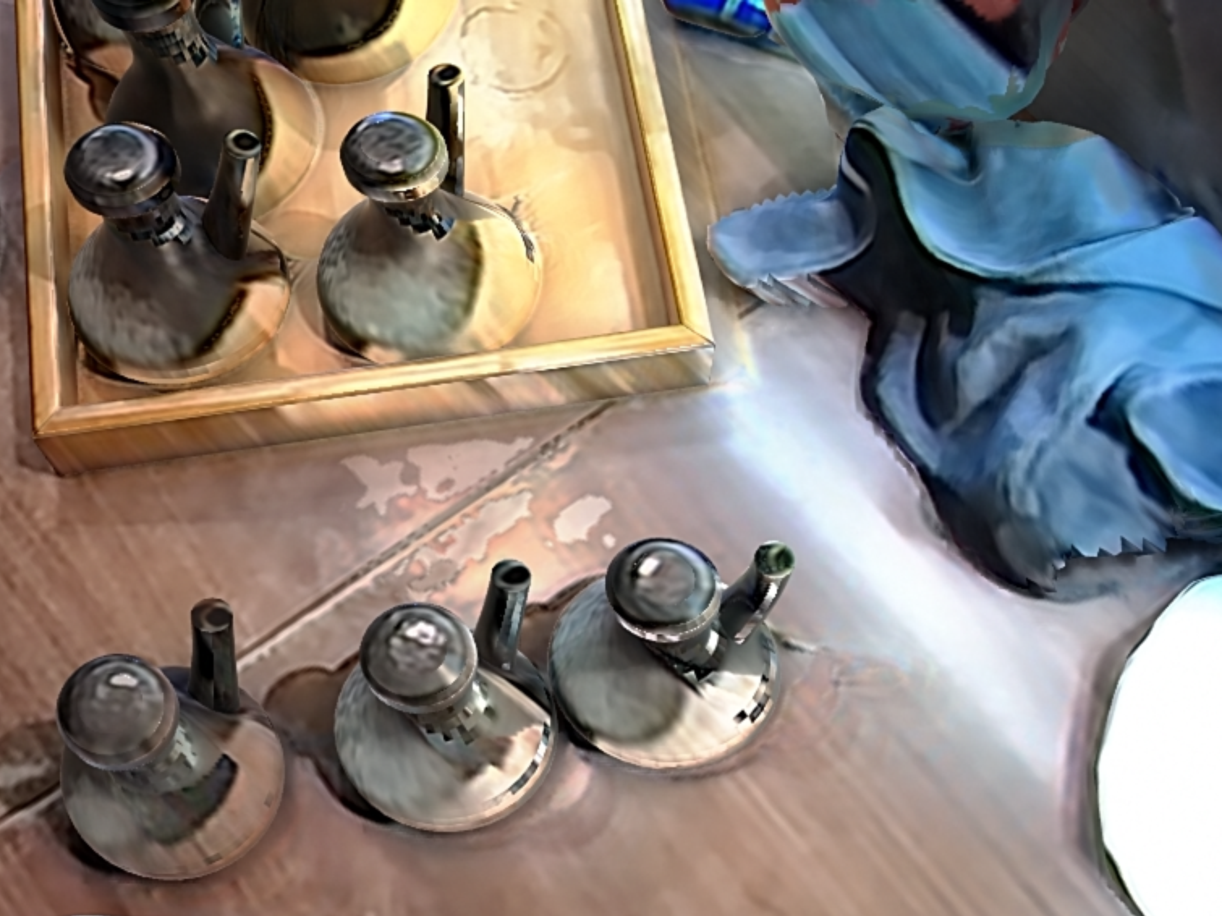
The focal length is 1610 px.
| the dark pot located at x=165, y=730 - width | 0.072 m |
